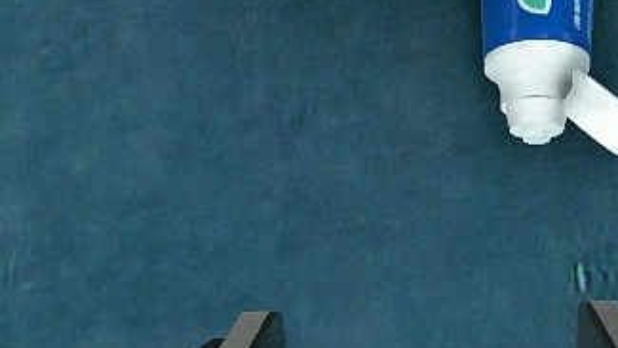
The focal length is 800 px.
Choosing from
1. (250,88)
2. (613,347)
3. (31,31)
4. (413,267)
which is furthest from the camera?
(31,31)

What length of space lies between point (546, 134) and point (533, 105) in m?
0.01

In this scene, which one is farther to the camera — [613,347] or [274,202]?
[274,202]

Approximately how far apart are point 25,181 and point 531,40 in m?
0.20

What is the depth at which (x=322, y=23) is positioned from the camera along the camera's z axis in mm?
312

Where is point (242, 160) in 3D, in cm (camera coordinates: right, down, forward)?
(-2.4, -0.5, 30.7)

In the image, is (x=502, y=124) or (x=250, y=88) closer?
(x=502, y=124)

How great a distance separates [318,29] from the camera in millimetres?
312

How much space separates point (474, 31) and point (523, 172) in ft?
0.19

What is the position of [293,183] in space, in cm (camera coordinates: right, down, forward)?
(-0.5, 0.4, 30.2)

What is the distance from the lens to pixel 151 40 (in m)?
0.32

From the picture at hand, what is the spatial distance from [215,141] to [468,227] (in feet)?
0.33

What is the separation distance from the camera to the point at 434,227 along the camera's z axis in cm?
28.9

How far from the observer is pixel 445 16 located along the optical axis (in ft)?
0.99

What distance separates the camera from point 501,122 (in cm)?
29.1

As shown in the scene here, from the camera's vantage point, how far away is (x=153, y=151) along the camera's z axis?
0.32 meters

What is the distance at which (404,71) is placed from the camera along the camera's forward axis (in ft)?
0.99
